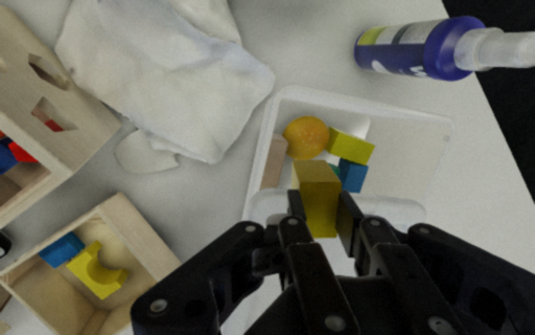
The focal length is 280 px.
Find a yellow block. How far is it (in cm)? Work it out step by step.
Pixel: (86, 266)
Opposite edges: (80, 251), (117, 288)
Size in pixels = sqrt((117 - 80)^2 + (288 - 251)^2) = 52 px
Physical size ≈ 6.2 cm
Distance = focal length * physical size / size in pixels = 280 * 6.2 / 52 = 33.4 cm
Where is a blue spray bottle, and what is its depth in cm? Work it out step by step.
Pixel: (397, 45)
Opposite edges: (417, 22), (424, 78)
Size in pixels = sqrt((424 - 417)^2 + (78 - 22)^2) = 56 px
Physical size ≈ 5.2 cm
Distance = focal length * physical size / size in pixels = 280 * 5.2 / 56 = 26.0 cm
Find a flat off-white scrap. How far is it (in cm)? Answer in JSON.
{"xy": [137, 155], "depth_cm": 33.6}
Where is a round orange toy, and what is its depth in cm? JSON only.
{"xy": [301, 143], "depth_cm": 35.3}
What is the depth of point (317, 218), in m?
0.163
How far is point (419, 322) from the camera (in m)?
0.069
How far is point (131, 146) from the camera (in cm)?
32.9
